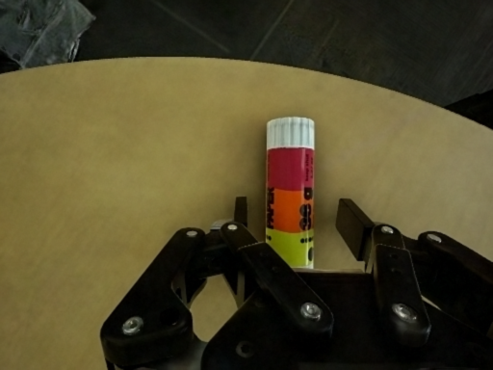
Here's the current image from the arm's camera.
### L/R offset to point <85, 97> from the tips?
13.8 centimetres to the left

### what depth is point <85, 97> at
17.1 centimetres

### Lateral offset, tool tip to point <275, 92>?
0.9 centimetres to the left

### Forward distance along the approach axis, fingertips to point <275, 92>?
3.2 centimetres

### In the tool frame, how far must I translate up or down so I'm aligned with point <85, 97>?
6.9 centimetres up

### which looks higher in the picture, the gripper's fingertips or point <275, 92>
point <275, 92>

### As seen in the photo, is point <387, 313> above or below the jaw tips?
below

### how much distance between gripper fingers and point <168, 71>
12.4 centimetres

